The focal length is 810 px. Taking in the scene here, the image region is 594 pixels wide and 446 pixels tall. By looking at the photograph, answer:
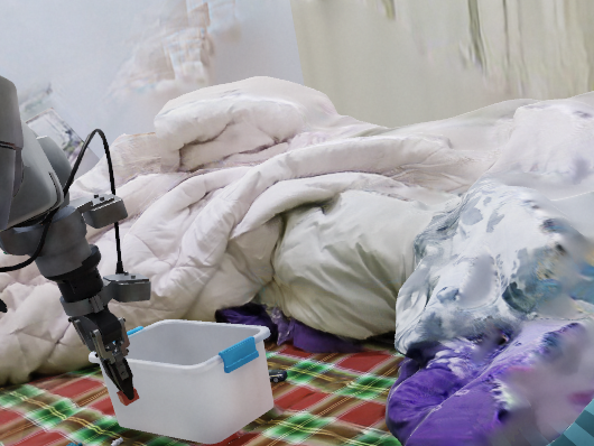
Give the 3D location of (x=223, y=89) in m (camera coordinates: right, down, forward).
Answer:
(-0.160, -0.292, 1.828)

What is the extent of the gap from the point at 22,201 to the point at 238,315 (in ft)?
2.989

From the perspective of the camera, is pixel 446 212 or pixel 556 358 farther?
pixel 446 212

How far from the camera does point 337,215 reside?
4.683 feet

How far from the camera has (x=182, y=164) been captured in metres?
1.810

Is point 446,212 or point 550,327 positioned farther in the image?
point 446,212

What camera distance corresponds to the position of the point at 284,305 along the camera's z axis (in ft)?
5.153

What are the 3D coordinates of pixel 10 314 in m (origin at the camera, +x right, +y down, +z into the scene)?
(-0.563, 0.182, 1.625)

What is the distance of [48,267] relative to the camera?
36.43 inches

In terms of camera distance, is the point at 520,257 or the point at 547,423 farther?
the point at 520,257

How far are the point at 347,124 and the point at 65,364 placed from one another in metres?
0.802

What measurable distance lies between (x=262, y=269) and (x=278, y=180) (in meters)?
0.175

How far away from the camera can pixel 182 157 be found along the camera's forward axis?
180.6 centimetres

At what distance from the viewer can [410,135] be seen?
1.541 m

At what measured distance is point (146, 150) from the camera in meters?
1.927

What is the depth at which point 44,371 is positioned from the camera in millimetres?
1635

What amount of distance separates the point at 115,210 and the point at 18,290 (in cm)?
78.6
